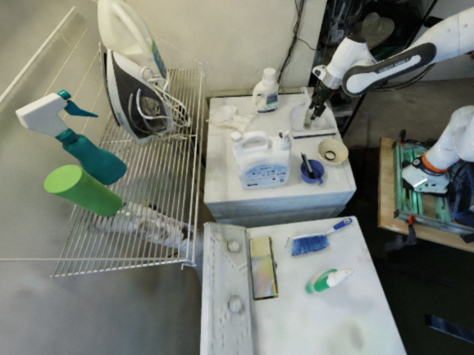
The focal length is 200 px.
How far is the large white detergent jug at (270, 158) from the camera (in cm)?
76.3
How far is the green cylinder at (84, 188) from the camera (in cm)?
42.5
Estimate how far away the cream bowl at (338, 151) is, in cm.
91.6
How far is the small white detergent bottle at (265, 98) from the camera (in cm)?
107.7
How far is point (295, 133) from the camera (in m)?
1.023
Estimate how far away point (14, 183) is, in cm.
38.5
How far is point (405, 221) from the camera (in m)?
0.991
